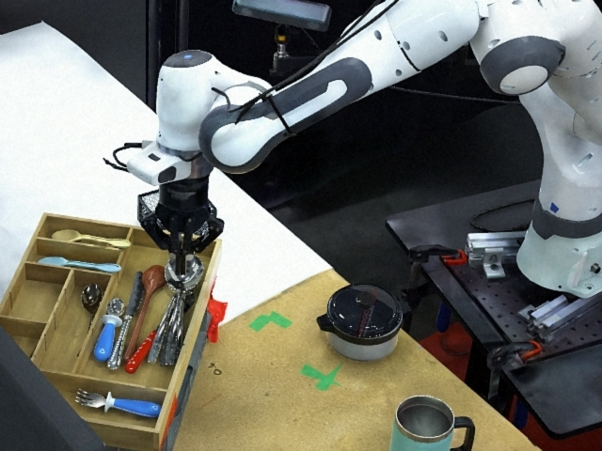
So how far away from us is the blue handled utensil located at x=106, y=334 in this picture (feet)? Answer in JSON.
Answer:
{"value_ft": 7.4}
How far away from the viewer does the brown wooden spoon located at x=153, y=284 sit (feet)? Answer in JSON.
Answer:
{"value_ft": 7.8}
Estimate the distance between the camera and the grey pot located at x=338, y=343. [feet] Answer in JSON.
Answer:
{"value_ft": 8.0}
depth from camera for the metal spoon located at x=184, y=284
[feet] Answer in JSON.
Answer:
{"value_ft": 7.8}
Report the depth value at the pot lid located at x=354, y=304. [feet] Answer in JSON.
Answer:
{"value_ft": 8.0}
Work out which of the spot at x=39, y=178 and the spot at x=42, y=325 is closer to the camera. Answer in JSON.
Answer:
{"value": "spot at x=42, y=325"}
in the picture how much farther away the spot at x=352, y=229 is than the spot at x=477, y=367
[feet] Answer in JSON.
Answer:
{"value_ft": 4.0}
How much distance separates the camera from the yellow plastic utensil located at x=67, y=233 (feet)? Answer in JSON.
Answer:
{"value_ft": 8.1}
